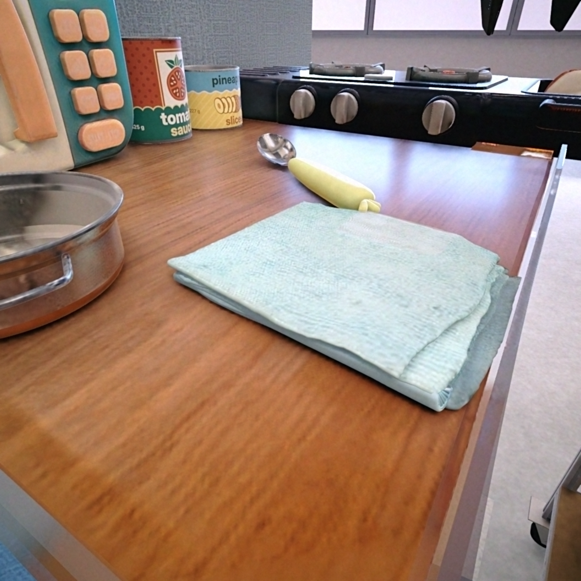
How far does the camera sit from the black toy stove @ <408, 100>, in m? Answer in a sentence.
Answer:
The black toy stove @ <408, 100> sits 0.369 meters from the camera.
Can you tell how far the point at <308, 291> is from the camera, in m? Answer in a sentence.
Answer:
The estimated depth of the point at <308, 291> from the camera is 0.148 meters.
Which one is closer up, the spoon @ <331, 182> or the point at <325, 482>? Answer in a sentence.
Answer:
Of the spoon @ <331, 182> and the point at <325, 482>, the shallower in depth is the point at <325, 482>.
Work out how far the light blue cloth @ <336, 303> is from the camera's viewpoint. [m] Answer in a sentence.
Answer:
The light blue cloth @ <336, 303> appears at a camera distance of 0.141 meters.
